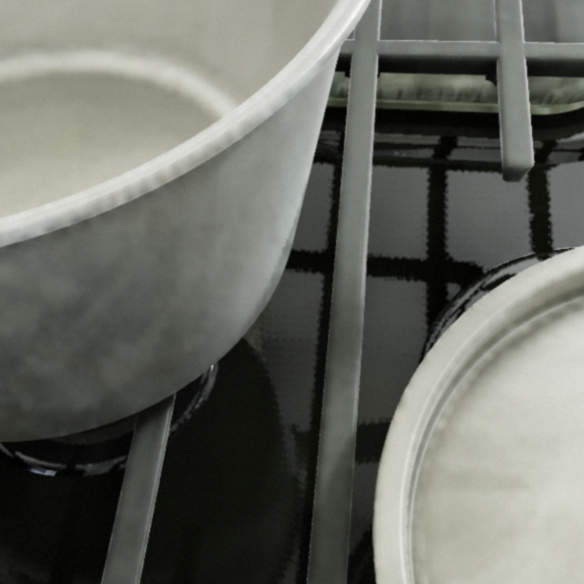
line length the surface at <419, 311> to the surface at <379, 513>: 0.14 m
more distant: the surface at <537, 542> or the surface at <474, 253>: The surface at <474, 253>
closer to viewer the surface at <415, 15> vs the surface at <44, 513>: The surface at <44, 513>
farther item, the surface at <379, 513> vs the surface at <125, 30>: The surface at <125, 30>
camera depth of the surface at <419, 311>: 0.31 m
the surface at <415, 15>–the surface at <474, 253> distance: 0.11 m
